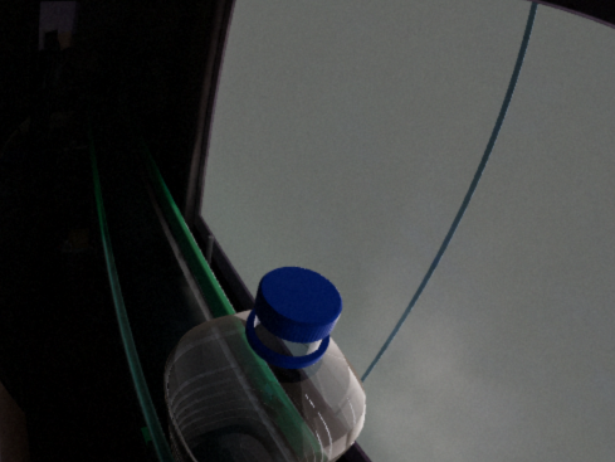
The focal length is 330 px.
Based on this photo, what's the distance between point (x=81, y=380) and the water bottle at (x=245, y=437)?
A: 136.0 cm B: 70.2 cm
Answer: A
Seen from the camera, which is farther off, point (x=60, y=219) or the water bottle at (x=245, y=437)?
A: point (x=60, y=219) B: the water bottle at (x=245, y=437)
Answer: A
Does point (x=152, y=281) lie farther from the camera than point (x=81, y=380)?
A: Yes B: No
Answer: B
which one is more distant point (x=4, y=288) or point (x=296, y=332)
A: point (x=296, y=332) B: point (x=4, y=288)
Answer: B
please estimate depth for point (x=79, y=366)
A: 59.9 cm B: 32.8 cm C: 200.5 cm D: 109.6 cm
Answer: D
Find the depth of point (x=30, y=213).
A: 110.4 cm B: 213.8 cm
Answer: A
